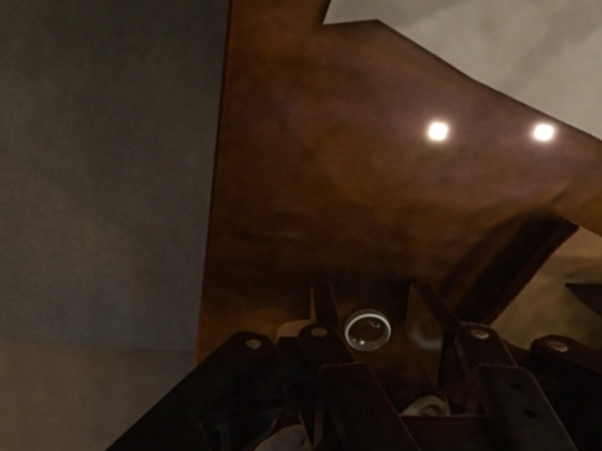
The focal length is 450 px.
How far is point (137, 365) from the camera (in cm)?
116.9
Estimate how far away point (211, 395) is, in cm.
9.8
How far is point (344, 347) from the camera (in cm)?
11.7
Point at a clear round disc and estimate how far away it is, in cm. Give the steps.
Location: (360, 335)
Edge pixels: (343, 330), (390, 330)
Apparent span = 390 - 343 = 47 px
Actual span ≈ 1.8 cm
Depth = focal length · actual span / apparent span = 450 · 1.8 / 47 = 17.2 cm
